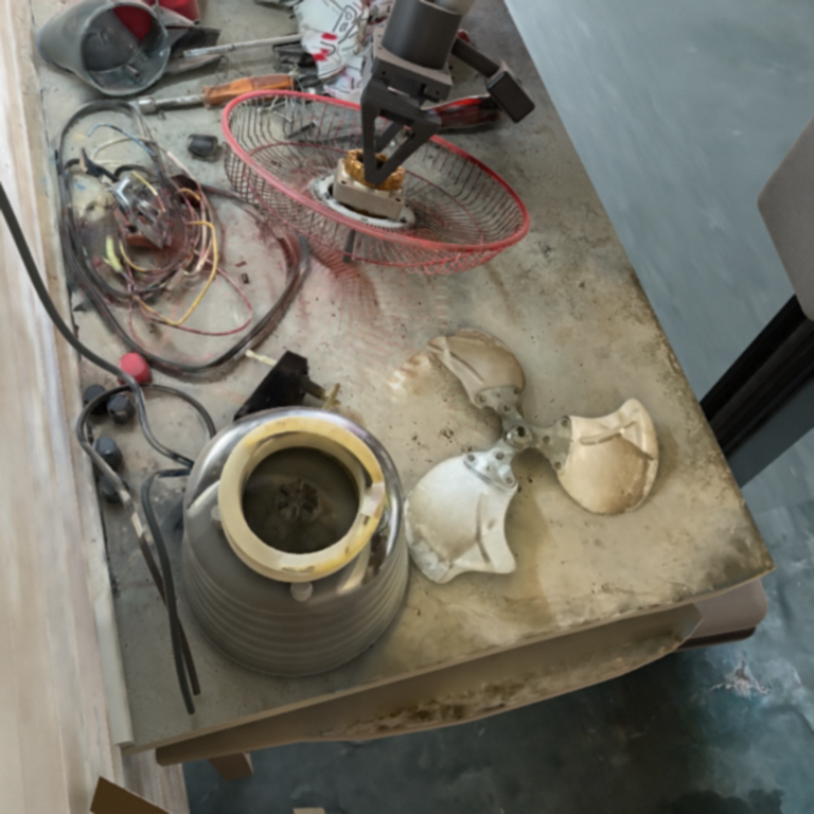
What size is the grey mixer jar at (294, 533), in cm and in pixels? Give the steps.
Actual span ≈ 20.2 cm
Edge pixels: (294, 407), (294, 675)
Span in pixels = 675 − 407 = 268 px
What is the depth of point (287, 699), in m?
0.660
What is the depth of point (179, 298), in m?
0.806
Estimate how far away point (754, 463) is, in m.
1.342
